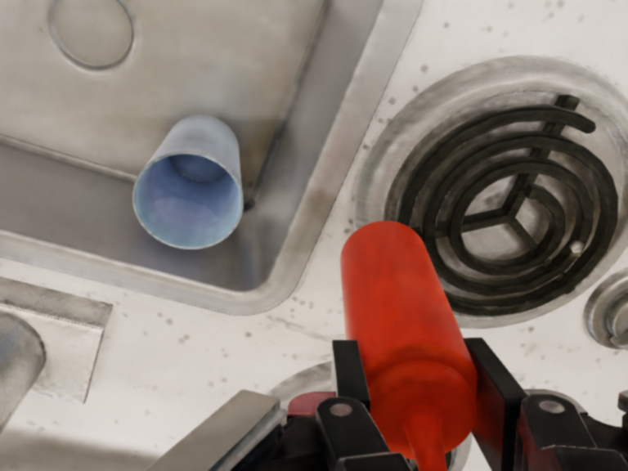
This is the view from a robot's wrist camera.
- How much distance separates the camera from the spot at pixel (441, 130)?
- 238 millimetres, roughly.
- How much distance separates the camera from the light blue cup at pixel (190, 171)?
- 313 millimetres, roughly.
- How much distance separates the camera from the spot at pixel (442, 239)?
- 265 millimetres, roughly.
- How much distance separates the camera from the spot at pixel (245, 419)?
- 107 millimetres, roughly.
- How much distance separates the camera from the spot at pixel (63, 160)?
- 304 millimetres, roughly.
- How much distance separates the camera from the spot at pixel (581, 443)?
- 105 millimetres, roughly.
